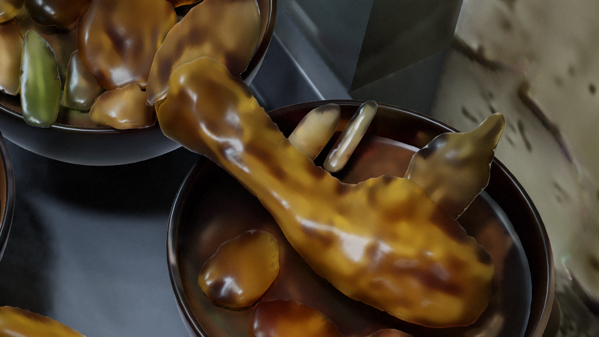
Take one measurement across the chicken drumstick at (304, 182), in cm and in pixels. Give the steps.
Actual span ≈ 10.9 cm
Edge pixels: (168, 80), (480, 314)
Span in the image = √((480 - 168)² + (314 - 80)²) = 390 px
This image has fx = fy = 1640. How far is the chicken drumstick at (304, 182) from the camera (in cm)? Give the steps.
Depth = focal length × actual span / span in the image = 1640 × 10.9 / 390 = 45.8 cm
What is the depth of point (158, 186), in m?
0.53
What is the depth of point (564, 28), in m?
0.52
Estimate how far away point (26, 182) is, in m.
0.53
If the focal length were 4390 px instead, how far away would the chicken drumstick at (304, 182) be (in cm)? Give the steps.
Depth = focal length × actual span / span in the image = 4390 × 10.9 / 390 = 122.7 cm
